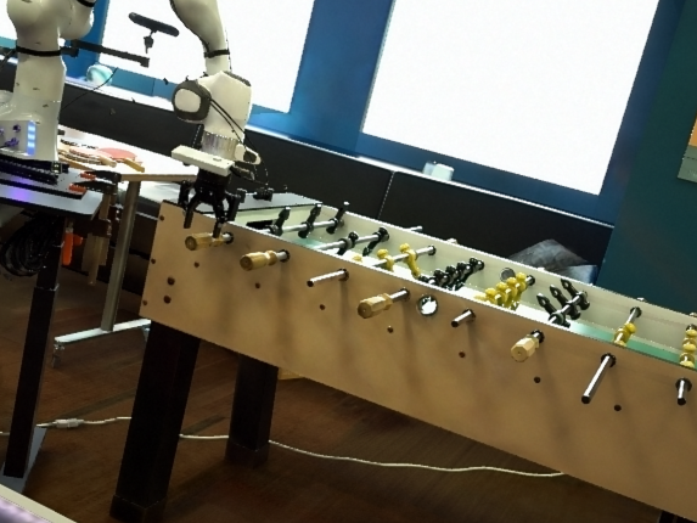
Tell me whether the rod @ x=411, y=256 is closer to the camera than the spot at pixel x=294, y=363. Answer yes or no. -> No.
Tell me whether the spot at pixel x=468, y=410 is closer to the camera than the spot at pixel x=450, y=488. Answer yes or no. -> Yes.
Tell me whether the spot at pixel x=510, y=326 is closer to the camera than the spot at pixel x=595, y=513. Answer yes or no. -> Yes.
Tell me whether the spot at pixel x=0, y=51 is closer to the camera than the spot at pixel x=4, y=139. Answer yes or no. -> No.
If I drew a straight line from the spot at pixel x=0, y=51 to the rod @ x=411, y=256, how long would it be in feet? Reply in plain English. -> It's about 4.2 feet.
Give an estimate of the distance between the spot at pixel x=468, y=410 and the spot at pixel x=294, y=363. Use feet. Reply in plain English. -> ~1.4 feet
